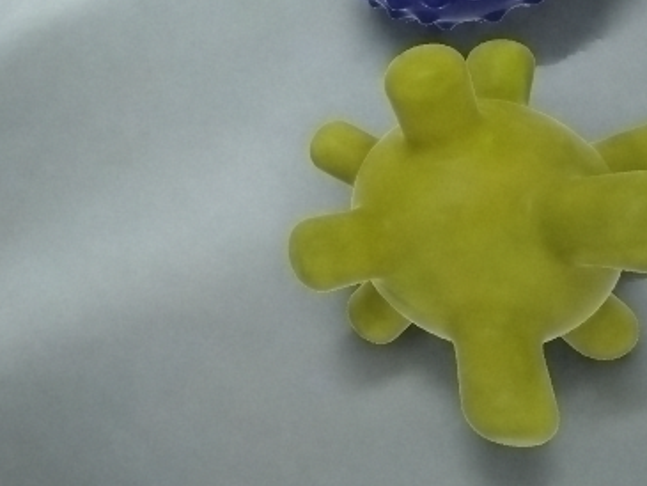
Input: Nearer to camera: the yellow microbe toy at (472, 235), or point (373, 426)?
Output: The yellow microbe toy at (472, 235).
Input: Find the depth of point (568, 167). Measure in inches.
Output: About 3.5 inches.
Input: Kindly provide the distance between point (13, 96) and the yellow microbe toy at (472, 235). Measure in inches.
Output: About 9.6 inches.
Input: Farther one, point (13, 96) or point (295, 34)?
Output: Point (13, 96).
